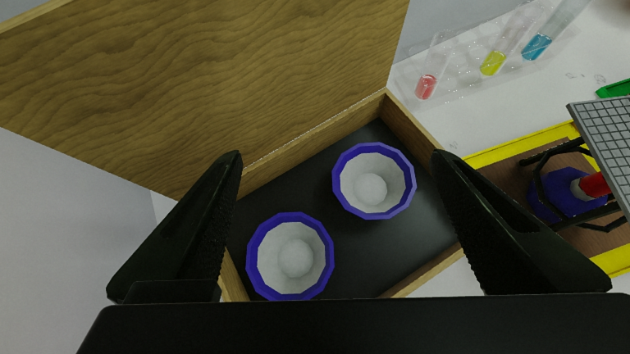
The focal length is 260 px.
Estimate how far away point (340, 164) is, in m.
0.27
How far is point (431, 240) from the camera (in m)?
0.27
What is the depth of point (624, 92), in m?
0.39
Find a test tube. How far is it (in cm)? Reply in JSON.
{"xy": [528, 10], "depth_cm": 32.8}
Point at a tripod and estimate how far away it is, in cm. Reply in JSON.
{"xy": [600, 211], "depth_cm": 24.8}
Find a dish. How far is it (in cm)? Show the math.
Pixel: (377, 193)
Endpoints: (332, 183), (415, 178)
Size in the image = √((415 - 332)² + (183 - 178)²) = 83 px
Real size ≈ 8.2 cm
Depth = focal length · real size / size in the image = 260 · 8.2 / 83 = 25.7 cm
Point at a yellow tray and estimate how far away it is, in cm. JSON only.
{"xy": [527, 140], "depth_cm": 37.9}
